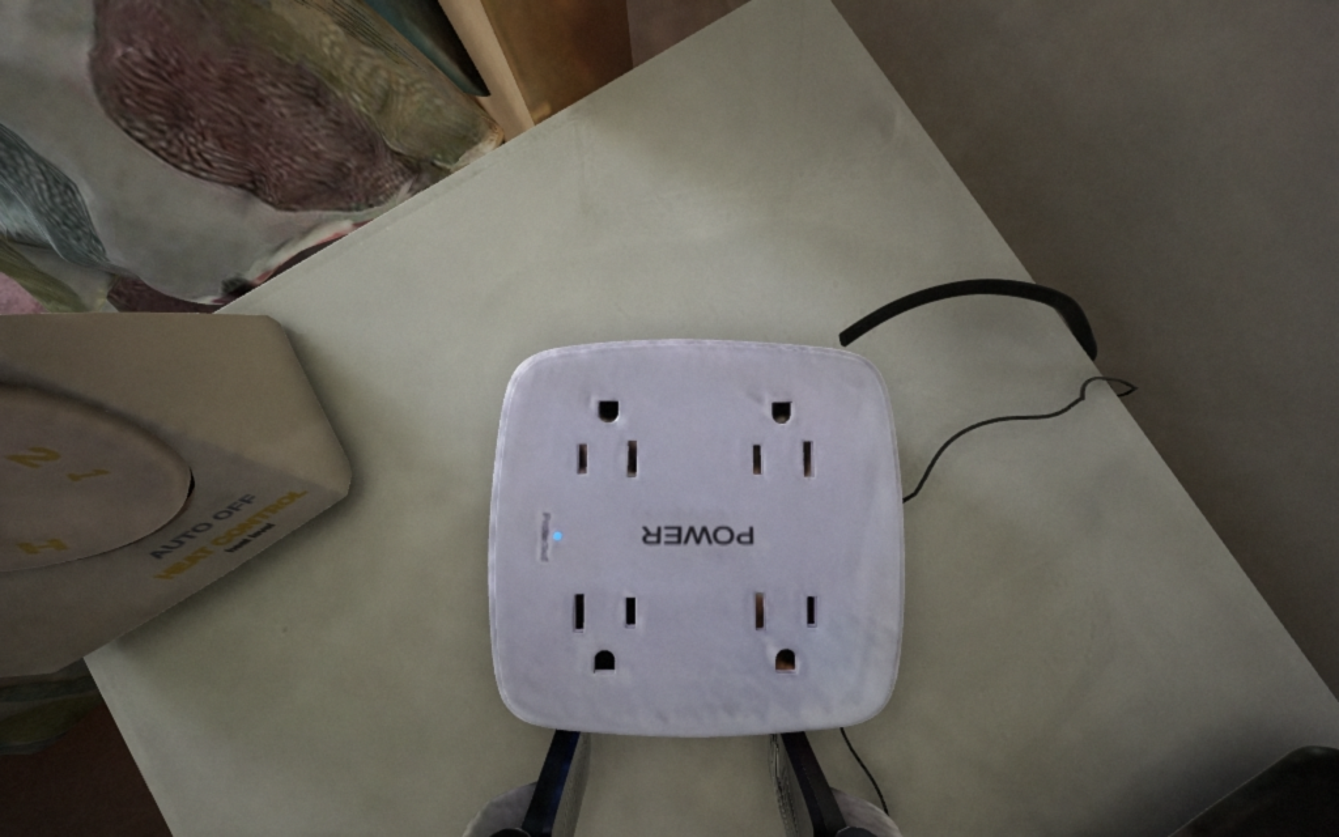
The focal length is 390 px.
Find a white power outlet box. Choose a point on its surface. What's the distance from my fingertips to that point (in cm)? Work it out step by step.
Where the fingertips would meet: pixel (677, 719), depth ≈ 11.9 cm
White power outlet box: pixel (710, 602), depth ≈ 9.6 cm
Ahead = object depth − fingertip depth = 9.6 − 11.9 = -2.3 cm
Right of the fingertips ≈ 0.8 cm
Down from the fingertips ≈ -4.7 cm
Distance = √(ahead² + right² + down²) = √((-2.3)² + 0.8² + (-4.7)²) = 5.3 cm
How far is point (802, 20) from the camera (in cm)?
15.4
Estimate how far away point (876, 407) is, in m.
0.099
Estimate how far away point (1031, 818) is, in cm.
13.1
